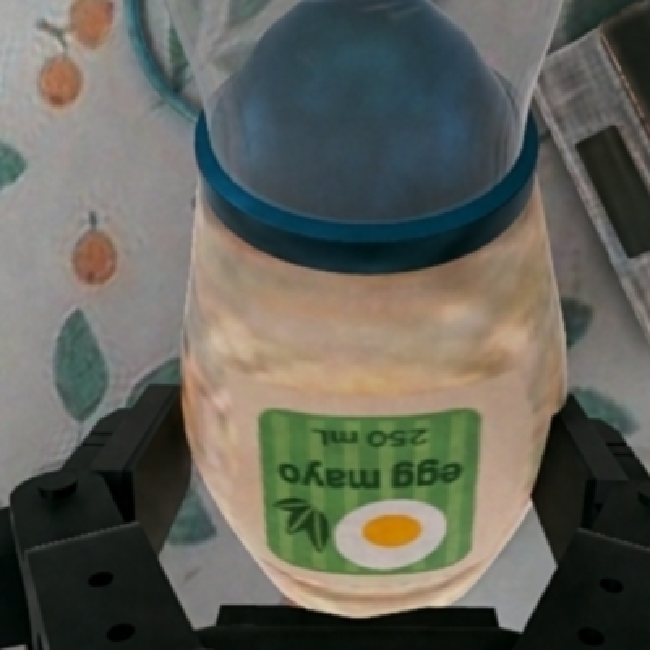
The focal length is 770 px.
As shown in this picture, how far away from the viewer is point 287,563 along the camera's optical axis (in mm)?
163

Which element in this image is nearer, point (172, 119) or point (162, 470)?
point (162, 470)

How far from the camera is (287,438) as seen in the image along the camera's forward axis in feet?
0.426

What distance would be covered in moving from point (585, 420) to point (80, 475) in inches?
3.26

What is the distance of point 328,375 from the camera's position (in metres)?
0.116

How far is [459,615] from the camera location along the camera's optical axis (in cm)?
8.7

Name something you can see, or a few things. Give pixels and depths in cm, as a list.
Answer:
- mayonnaise bottle (355, 313): 10.4 cm
- blue ring (182, 109): 30.1 cm

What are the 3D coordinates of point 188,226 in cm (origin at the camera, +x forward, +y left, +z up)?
(30.6, 5.3, 3.9)

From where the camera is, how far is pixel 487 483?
13.9 centimetres

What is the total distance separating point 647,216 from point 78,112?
232 mm

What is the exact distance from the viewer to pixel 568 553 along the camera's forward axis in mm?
85

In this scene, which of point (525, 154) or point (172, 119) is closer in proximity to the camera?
point (525, 154)

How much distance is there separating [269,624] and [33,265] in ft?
0.927

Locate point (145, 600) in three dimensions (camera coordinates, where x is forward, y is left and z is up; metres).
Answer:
(0.079, 0.018, -0.027)

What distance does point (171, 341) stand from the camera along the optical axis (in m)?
0.308

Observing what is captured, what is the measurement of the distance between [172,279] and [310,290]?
0.215 meters

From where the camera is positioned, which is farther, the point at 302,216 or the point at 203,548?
the point at 203,548

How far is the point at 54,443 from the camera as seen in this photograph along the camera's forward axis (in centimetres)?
33.0
